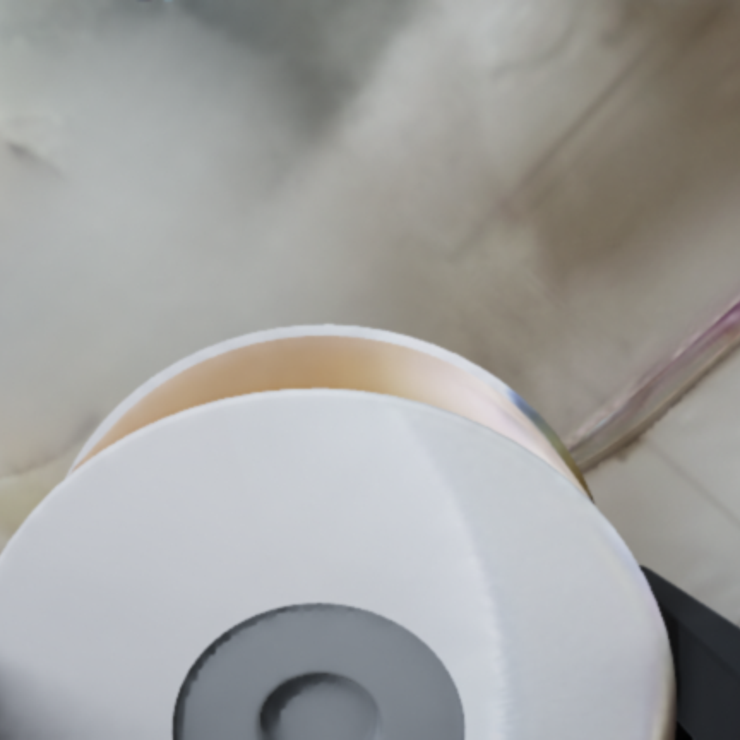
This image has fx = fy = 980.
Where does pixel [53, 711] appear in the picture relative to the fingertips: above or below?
below
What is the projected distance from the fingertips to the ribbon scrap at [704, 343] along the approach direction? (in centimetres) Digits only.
8.6
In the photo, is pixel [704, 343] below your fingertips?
no
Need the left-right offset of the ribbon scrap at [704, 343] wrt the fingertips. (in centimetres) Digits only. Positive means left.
-7.5
